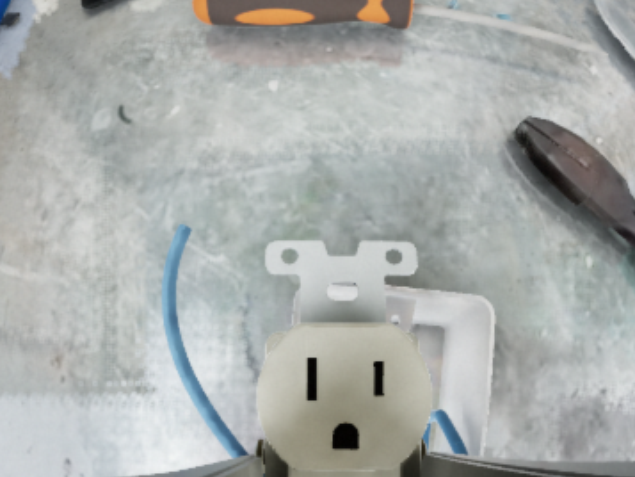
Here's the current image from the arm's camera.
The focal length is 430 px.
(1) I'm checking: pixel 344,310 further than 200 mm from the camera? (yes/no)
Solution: no
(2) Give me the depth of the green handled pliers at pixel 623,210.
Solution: approximately 161 mm
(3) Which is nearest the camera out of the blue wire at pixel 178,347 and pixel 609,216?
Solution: the blue wire at pixel 178,347
